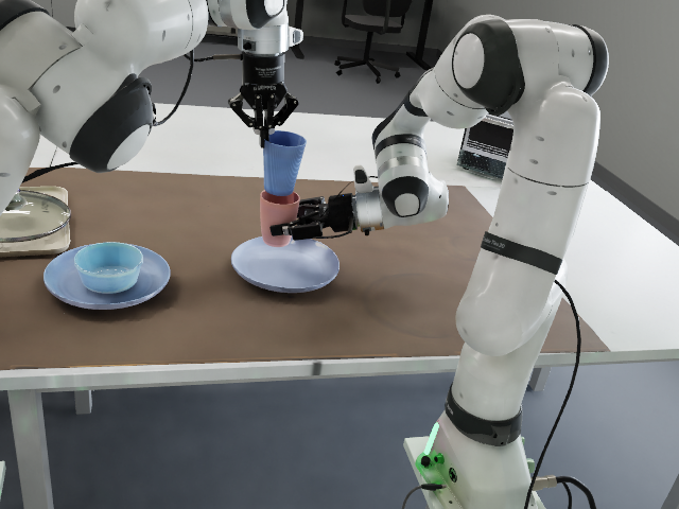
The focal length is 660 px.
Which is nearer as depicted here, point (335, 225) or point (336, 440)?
point (335, 225)

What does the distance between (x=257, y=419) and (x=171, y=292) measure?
2.971ft

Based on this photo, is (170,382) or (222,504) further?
(222,504)

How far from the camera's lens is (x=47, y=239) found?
1.37 m

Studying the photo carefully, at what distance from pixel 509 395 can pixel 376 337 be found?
0.985 feet

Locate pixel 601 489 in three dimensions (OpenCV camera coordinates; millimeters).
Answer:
(783, 704, 1976)

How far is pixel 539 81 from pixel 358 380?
1.60 metres

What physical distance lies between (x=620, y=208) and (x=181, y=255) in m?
1.30

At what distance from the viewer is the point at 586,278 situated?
153.4 cm

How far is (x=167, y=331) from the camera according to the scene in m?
1.16

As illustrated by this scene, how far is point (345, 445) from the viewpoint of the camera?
6.571 feet

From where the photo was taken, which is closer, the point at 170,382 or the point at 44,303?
the point at 170,382

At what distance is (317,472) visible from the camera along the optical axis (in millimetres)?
1899

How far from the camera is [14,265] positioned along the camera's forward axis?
4.189 ft

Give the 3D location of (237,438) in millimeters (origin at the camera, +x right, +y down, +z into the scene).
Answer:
(-303, 546, 1975)

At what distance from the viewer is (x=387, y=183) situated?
1.20 metres

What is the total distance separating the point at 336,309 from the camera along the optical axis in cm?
128.6

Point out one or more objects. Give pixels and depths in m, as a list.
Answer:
- pink cup (268,214): 1.303 m
- blue plate (283,268): 1.376 m
- light blue bowl (99,276): 1.180 m
- blue cup (275,163): 1.249 m
